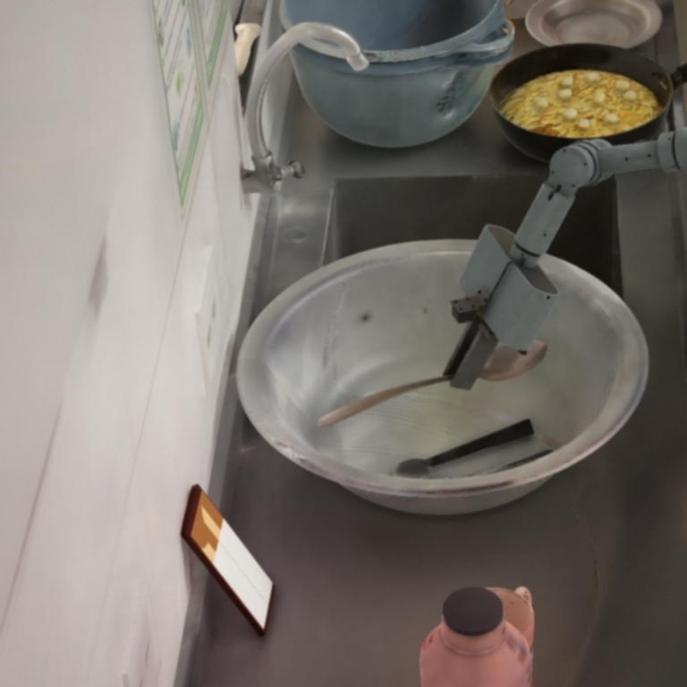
Please report the distance between the lens and the thin rectangular slab at (x=206, y=529). [m] Answer in JSON.
=> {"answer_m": 2.44}
Please report the distance between the lens and the black utensil at (x=423, y=468). [m] Answer in JSON.
=> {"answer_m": 2.69}
Please report the distance between the lens and the metal tap at (x=262, y=182). [m] Answer in JSON.
=> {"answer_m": 2.91}
Please report the distance between the lens and the point at (x=253, y=142). [m] Answer in JSON.
=> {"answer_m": 2.88}
Please report the distance between the lens and the point at (x=576, y=94). [m] Answer in JSON.
=> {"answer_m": 3.28}
Please report the distance between the lens and the point at (x=556, y=382). [m] Answer in JSON.
=> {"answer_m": 2.79}
